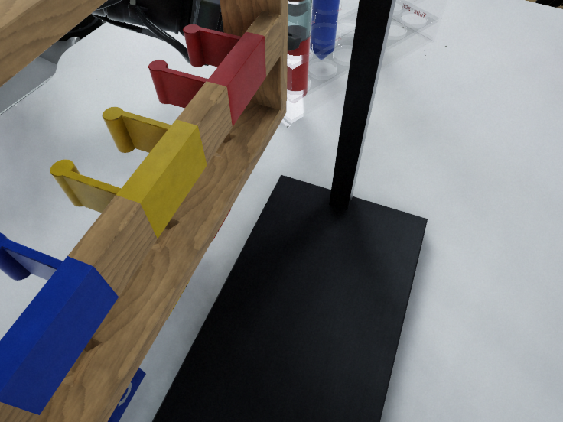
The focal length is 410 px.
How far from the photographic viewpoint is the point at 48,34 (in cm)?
8.1

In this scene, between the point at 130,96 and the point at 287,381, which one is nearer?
the point at 287,381

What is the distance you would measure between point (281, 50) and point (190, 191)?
8.5cm

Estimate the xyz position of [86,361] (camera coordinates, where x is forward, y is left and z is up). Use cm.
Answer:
(15.9, 7.6, -5.9)

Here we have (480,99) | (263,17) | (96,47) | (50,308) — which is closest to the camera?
(50,308)

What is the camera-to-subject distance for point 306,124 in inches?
16.59

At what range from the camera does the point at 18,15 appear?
0.243 ft

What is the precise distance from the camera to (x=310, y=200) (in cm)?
34.5

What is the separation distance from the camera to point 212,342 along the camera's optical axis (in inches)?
10.89

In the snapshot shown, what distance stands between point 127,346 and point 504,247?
0.301 m

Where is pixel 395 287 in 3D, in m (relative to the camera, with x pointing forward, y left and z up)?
(0.299, -0.084, -0.056)

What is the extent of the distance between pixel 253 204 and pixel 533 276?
234mm

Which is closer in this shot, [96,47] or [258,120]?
[258,120]

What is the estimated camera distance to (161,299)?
173 millimetres

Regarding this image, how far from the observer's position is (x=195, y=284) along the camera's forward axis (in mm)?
319

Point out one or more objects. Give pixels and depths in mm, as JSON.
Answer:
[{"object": "black stand", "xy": [270, 371], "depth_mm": 265}]

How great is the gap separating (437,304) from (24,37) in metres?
0.302

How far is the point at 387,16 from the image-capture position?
203mm
